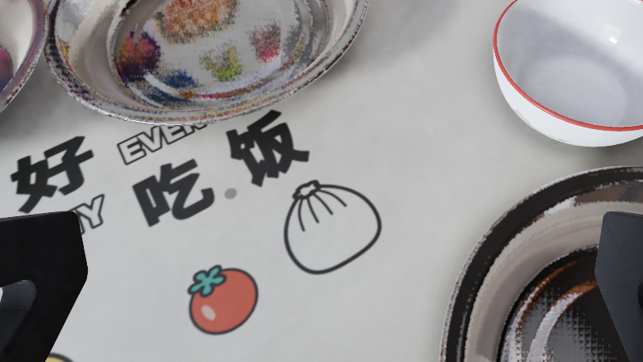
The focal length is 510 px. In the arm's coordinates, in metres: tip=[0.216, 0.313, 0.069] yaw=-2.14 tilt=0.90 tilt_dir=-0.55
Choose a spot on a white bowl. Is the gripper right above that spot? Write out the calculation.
White bowl: pixel (556, 66)
Spot straight below the gripper: (359, 352)
Offset right in the picture ~ 0.098 m
Offset up in the picture ~ 0.131 m
Picture right, in the arm's axes = (cos(yaw), sin(yaw)) = (cos(-2.14), sin(-2.14)) = (-0.539, -0.842)
Picture up, in the arm's axes = (-sin(yaw), cos(yaw)) = (0.842, -0.539)
Move = offset right * picture right + offset up * picture up = 0.098 * (-0.539, -0.842) + 0.131 * (0.842, -0.539) = (0.057, -0.153) m
Goal = tip + move = (0.216, 0.313) + (0.057, -0.153) = (0.273, 0.160) m
Length of the move = sqrt(0.057**2 + (-0.153)**2) = 0.163 m
Lined up (within 0.02 m)? 0.163 >= 0.02, so no
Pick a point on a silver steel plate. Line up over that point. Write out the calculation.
Silver steel plate: pixel (256, 0)
Spot straight below the gripper: (359, 352)
Offset right in the picture ~ -0.059 m
Offset up in the picture ~ 0.185 m
Picture right, in the arm's axes = (cos(yaw), sin(yaw)) = (cos(-2.14), sin(-2.14)) = (-0.539, -0.842)
Picture up, in the arm's axes = (-sin(yaw), cos(yaw)) = (0.842, -0.539)
Move = offset right * picture right + offset up * picture up = -0.059 * (-0.539, -0.842) + 0.185 * (0.842, -0.539) = (0.188, -0.050) m
Goal = tip + move = (0.216, 0.313) + (0.188, -0.050) = (0.404, 0.263) m
Length of the move = sqrt(0.188**2 + (-0.050)**2) = 0.195 m
Already lined up (within 0.02 m)? 0.195 >= 0.02, so no
